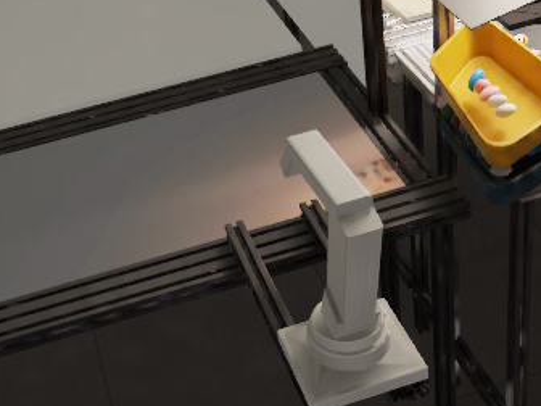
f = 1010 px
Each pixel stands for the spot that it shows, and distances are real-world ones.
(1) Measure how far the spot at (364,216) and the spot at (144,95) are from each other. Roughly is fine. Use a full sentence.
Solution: The estimated distance from the spot at (144,95) to the spot at (364,216) is 101 cm.
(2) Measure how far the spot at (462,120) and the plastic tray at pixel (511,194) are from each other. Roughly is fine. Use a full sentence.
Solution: The estimated distance from the plastic tray at pixel (511,194) to the spot at (462,120) is 15 cm.
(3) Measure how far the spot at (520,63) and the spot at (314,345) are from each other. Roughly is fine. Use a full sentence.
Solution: The estimated distance from the spot at (314,345) to the spot at (520,63) is 69 cm.
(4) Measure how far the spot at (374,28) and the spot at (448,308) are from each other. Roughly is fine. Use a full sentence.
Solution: The estimated distance from the spot at (448,308) to the spot at (374,28) is 50 cm.
